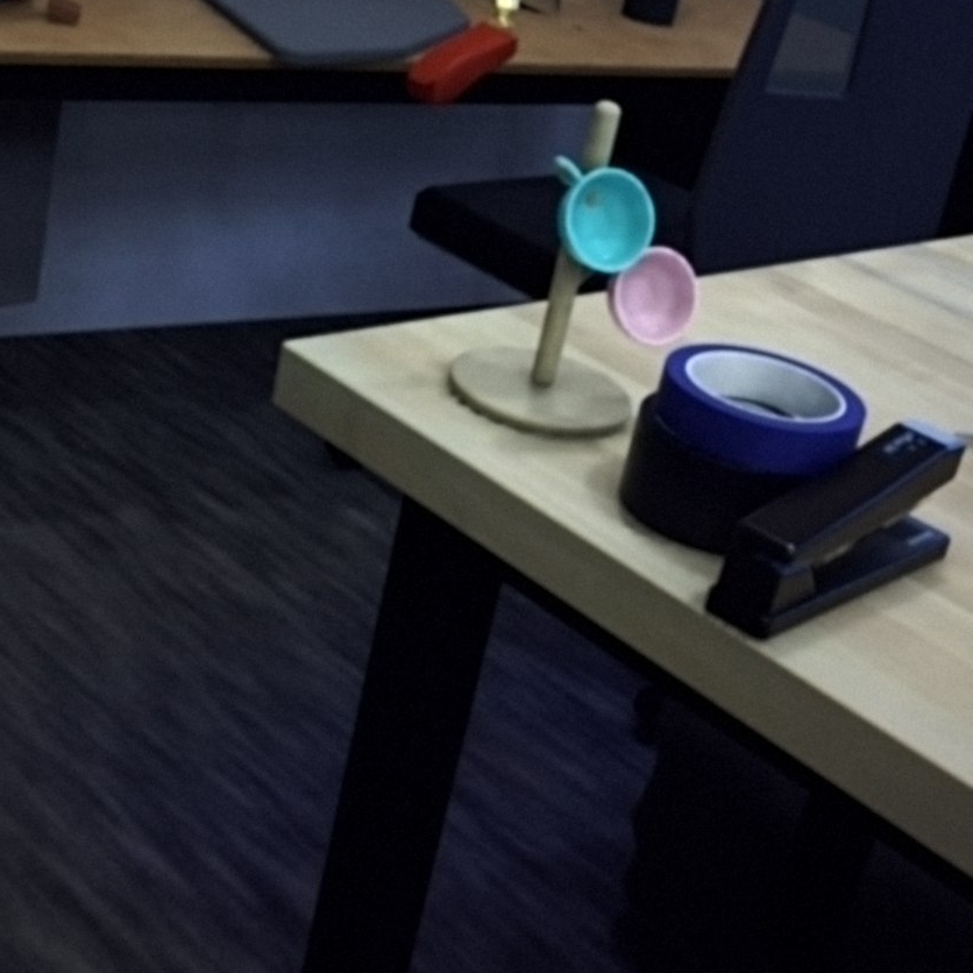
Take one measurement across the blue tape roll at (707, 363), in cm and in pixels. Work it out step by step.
True size ≈ 9.9 cm
Edges: (658, 380), (859, 438)
Size in pixels = sqrt((859 - 658)^2 + (438 - 380)^2) = 209 px
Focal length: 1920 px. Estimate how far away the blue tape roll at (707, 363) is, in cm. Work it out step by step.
Distance = focal length * true size / size in pixels = 1920 * 9.9 / 209 = 90.9 cm
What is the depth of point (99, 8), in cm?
241.4
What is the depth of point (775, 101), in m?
2.279
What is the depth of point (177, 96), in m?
2.340
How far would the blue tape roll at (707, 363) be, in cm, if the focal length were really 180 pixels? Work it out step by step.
Distance = focal length * true size / size in pixels = 180 * 9.9 / 209 = 8.5 cm
